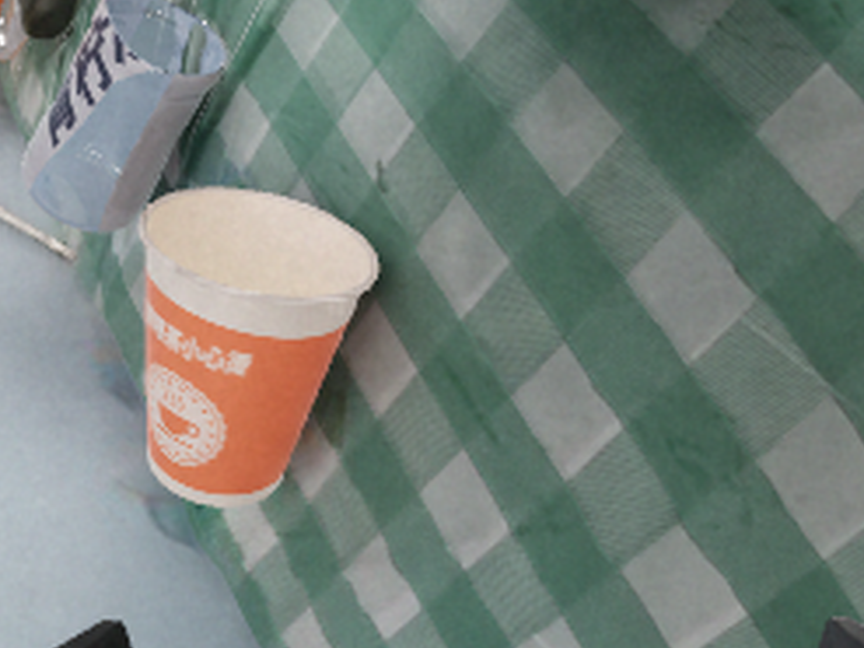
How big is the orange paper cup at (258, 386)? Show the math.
Actual size ≈ 12.8 cm
Opposite edges: (258, 192), (258, 500)
Size in pixels = 500 - 192 = 308 px
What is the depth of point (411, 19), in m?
0.341
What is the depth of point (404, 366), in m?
0.358
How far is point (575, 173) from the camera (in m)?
0.300
